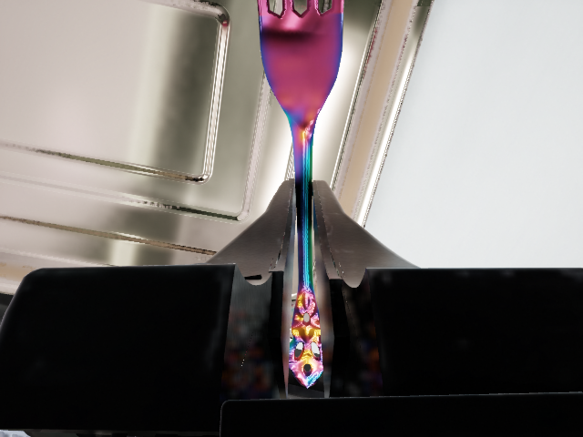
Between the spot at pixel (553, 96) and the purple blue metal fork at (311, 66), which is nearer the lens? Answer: purple blue metal fork at (311, 66)
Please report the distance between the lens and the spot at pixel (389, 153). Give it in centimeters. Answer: 22.7
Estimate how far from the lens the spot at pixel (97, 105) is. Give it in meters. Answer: 0.213
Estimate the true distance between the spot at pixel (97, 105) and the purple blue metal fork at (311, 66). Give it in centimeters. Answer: 13.2
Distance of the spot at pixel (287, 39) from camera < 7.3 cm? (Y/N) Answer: N
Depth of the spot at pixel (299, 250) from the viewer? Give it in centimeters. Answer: 15.9
